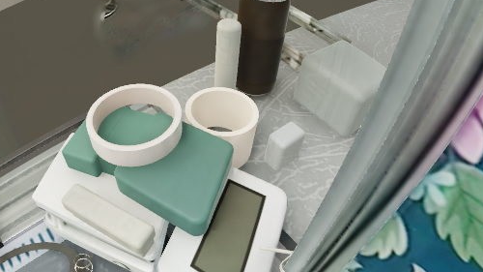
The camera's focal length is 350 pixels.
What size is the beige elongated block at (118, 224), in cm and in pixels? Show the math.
Real size ≈ 8.8 cm
Opposite edges: (65, 194), (153, 244)
Apparent size = √((153 - 65)² + (244 - 194)²) = 101 px
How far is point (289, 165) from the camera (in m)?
0.41
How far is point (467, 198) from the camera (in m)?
0.14
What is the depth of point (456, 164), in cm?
13.4
